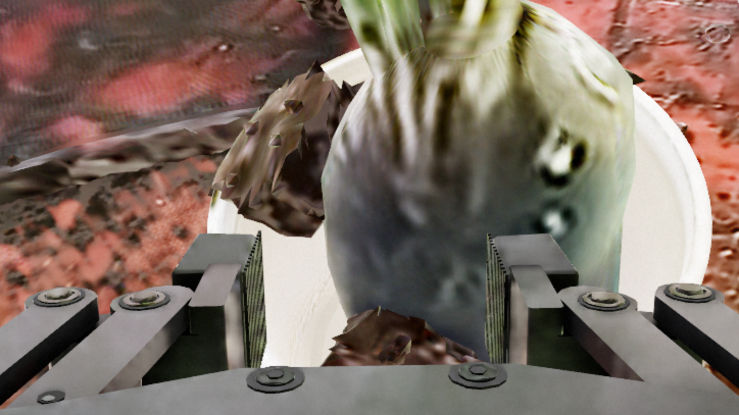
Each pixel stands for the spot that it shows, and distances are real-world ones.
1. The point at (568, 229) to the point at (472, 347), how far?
3.5 cm
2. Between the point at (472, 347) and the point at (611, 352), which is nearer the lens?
the point at (611, 352)
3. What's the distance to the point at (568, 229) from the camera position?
16.3 cm
